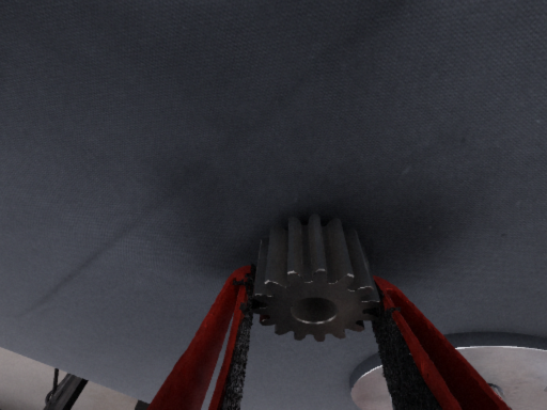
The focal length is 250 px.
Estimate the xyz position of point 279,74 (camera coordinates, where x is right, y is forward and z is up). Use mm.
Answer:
(2, 68, 35)

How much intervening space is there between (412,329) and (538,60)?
0.079m

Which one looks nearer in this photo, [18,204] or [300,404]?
[18,204]

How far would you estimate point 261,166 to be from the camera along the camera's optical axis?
84 millimetres

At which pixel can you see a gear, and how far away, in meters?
(311, 268), 0.077 meters

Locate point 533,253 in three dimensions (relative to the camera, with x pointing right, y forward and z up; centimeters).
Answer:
(10.2, 9.8, -1.9)

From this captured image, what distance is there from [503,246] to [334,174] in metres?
0.075

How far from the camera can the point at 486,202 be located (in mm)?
86

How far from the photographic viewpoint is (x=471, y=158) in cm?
7.8

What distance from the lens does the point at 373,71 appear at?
0.215ft

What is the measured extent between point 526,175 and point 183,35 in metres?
0.110

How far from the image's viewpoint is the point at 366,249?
0.104 metres

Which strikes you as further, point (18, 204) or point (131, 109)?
point (18, 204)

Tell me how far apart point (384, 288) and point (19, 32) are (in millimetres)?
131

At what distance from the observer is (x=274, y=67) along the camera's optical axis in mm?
67

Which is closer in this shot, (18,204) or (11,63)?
(11,63)

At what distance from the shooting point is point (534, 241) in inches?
3.74

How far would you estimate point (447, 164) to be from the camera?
79 millimetres
